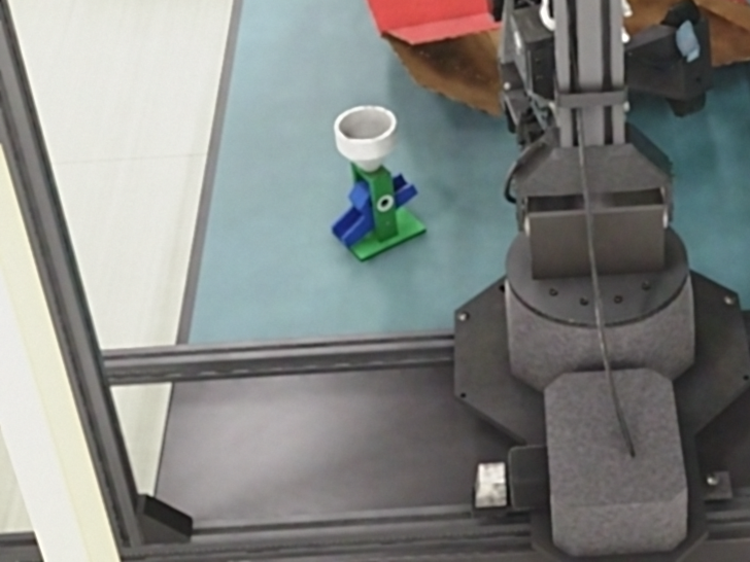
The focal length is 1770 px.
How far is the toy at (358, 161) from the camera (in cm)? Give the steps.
Actual size ≈ 11.4 cm
Opposite edges: (344, 113), (386, 250)
Size in the image = √((386 - 344)² + (250 - 113)²) = 143 px
Depth = focal length · actual size / size in the image = 1770 · 11.4 / 143 = 141.1 cm
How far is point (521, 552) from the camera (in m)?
1.143
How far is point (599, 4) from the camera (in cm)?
104.9
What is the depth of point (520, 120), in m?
1.260
